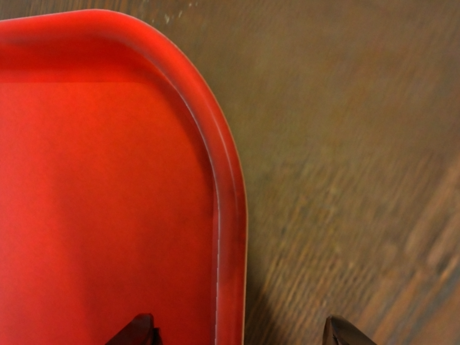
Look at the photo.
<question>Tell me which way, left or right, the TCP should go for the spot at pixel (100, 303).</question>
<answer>left</answer>
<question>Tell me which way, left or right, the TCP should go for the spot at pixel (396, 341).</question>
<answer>right</answer>
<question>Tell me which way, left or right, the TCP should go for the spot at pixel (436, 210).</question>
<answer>right</answer>
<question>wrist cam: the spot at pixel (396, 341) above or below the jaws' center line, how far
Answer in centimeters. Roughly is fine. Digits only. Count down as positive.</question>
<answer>+3</answer>
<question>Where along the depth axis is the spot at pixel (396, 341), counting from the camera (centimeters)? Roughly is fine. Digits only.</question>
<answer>14</answer>
